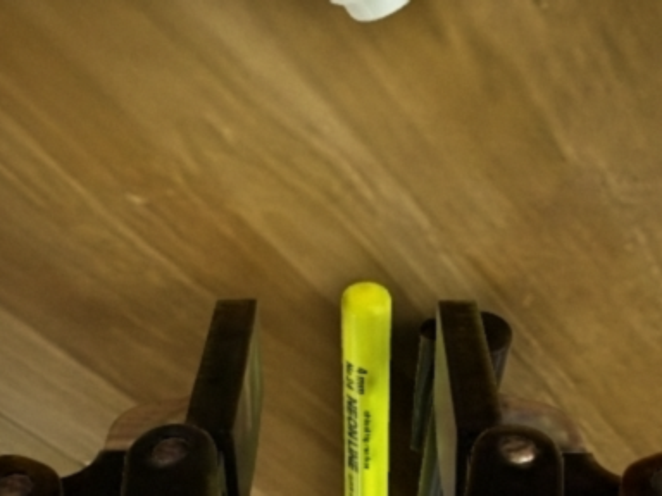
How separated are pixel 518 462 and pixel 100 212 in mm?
87

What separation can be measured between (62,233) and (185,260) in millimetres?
22

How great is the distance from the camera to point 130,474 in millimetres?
116

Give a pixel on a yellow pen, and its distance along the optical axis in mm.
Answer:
(369, 460), 192 mm

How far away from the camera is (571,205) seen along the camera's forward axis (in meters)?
0.16

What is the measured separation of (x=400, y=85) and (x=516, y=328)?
61 mm

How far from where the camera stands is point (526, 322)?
178 millimetres

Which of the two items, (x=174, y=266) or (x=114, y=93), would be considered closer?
(x=114, y=93)

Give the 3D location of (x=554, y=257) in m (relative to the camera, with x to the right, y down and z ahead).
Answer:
(0.042, 0.002, 0.166)

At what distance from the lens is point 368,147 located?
0.15 metres

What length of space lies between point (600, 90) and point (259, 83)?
54 millimetres

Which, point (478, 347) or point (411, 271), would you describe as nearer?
point (478, 347)

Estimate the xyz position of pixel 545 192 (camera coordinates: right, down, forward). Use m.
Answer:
(0.037, -0.010, 0.156)

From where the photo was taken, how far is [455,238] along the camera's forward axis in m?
0.16

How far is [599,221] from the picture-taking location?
0.526ft

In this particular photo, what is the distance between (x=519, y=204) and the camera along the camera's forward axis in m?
0.16

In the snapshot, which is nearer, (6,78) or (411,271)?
(6,78)

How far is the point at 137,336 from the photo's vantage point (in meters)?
0.18
